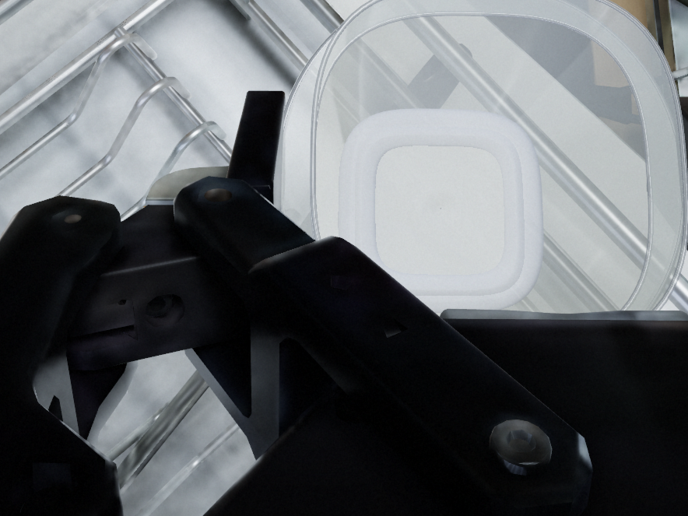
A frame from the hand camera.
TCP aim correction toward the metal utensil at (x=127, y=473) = left 0.101 metres and down 0.172 metres
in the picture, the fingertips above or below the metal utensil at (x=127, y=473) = above
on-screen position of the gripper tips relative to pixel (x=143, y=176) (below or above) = above
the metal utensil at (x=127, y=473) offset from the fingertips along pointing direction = 0.065 metres
